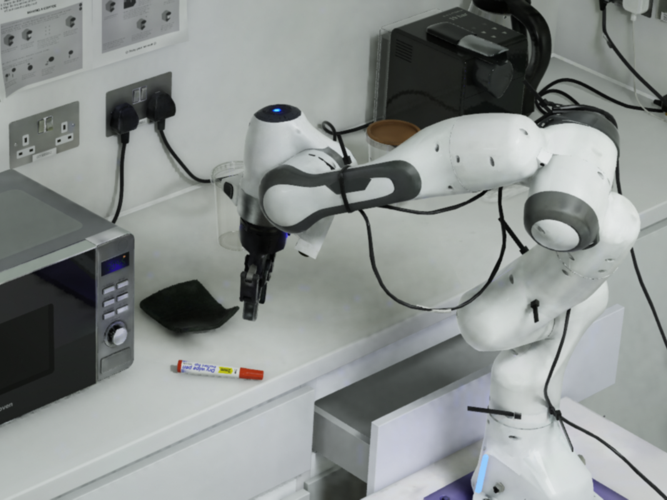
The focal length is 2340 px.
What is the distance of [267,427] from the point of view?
12.209ft

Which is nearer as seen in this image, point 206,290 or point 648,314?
point 206,290

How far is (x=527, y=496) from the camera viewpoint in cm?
362.3

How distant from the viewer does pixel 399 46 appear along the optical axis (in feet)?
14.202

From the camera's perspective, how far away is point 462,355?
4.141 metres

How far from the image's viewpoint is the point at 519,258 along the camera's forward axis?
11.453 ft

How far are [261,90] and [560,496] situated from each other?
3.485 feet

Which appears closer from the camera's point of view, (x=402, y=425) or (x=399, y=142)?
(x=402, y=425)

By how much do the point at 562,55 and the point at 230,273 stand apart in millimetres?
1166

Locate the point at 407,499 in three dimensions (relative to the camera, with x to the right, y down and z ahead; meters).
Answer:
(0.118, 0.399, 3.727)

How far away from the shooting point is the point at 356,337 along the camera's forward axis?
380.6 cm

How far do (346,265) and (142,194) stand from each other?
407 millimetres

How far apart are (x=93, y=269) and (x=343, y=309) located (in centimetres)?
53.3

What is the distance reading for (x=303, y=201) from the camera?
131.84 inches

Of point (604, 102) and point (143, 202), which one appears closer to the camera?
point (143, 202)

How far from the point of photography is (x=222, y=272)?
397.1 centimetres

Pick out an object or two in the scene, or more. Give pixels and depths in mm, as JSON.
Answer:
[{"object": "double wall socket", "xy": [37, 140], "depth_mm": 3925}]

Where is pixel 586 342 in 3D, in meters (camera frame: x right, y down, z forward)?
(0.435, 0.158, 4.011)
